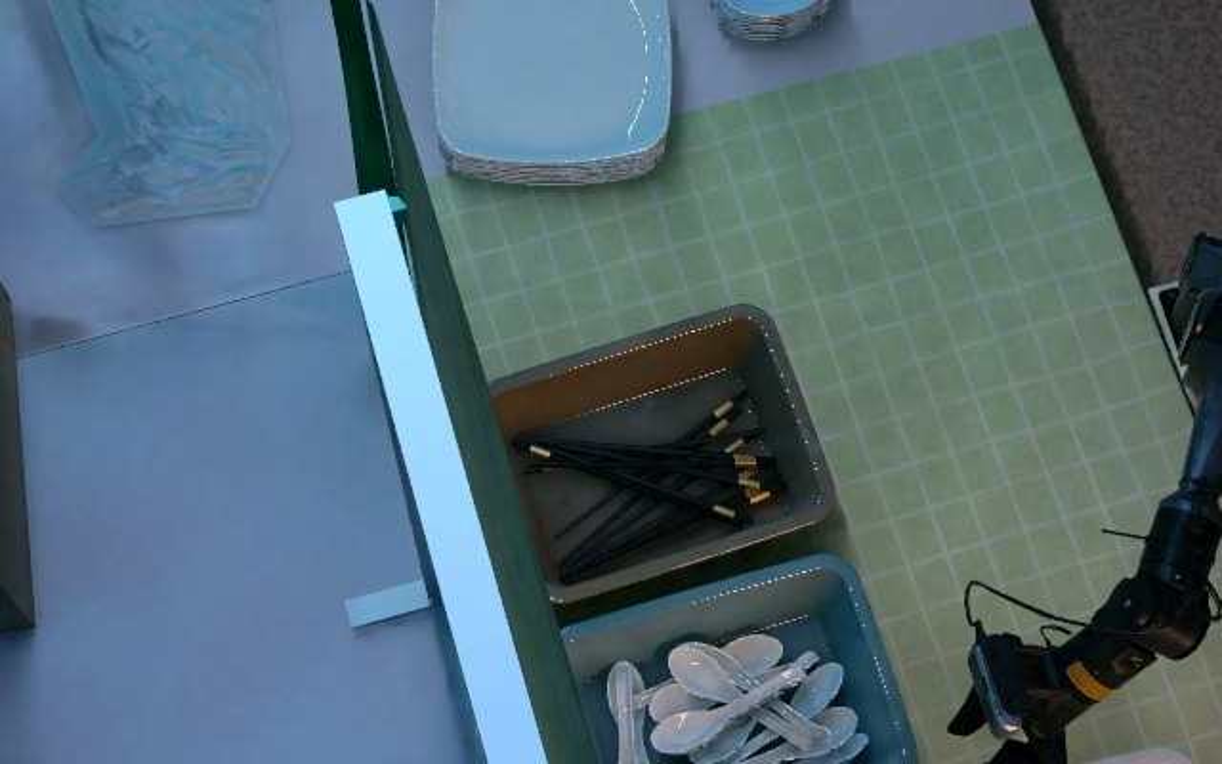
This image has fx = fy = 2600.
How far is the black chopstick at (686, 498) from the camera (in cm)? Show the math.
True size ≈ 15.9 cm
Edges: (600, 467), (753, 522)
Size in the image = √((753 - 600)² + (522 - 467)²) = 163 px
Distance = focal length × true size / size in the image = 2600 × 15.9 / 163 = 253.6 cm
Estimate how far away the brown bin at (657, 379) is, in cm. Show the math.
True size ≈ 23.3 cm
Edges: (628, 336), (698, 562)
Size in the image = √((698 - 628)² + (562 - 336)²) = 237 px
Distance = focal length × true size / size in the image = 2600 × 23.3 / 237 = 255.6 cm
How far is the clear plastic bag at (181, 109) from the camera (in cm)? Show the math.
True size ≈ 20.1 cm
Edges: (89, 113), (285, 106)
Size in the image = √((285 - 89)² + (113 - 106)²) = 196 px
Distance = focal length × true size / size in the image = 2600 × 20.1 / 196 = 266.6 cm
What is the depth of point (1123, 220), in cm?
345.4
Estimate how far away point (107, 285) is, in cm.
261.1
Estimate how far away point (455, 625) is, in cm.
163.0
